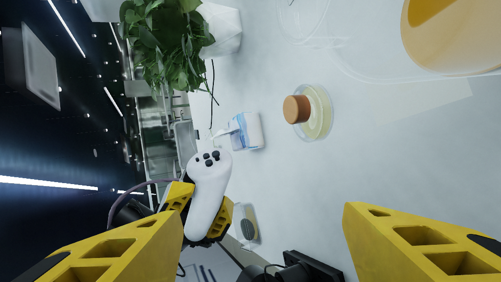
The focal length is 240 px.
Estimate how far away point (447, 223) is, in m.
0.069
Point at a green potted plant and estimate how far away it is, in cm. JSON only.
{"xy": [184, 29], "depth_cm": 57.5}
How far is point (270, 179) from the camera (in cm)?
65.8
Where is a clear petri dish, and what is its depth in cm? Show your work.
Location: (322, 112)
Edge pixels: (313, 82), (313, 142)
Apparent size = 142 - 82 = 60 px
Actual size: about 9.9 cm
Distance from the camera = focal length * actual size / apparent size = 240 * 9.9 / 60 = 39.6 cm
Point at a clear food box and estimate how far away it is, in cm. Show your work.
Location: (256, 237)
Edge pixels: (240, 202), (252, 250)
Apparent size = sqrt((252 - 240)^2 + (250 - 202)^2) = 49 px
Actual size: about 15.4 cm
Distance from the camera = focal length * actual size / apparent size = 240 * 15.4 / 49 = 75.4 cm
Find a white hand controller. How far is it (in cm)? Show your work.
Location: (208, 179)
Edge pixels: (206, 233), (210, 148)
Apparent size = sqrt((210 - 206)^2 + (233 - 148)^2) = 85 px
Actual size: about 12.2 cm
Distance from the camera = focal length * actual size / apparent size = 240 * 12.2 / 85 = 34.4 cm
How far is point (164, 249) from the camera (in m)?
0.081
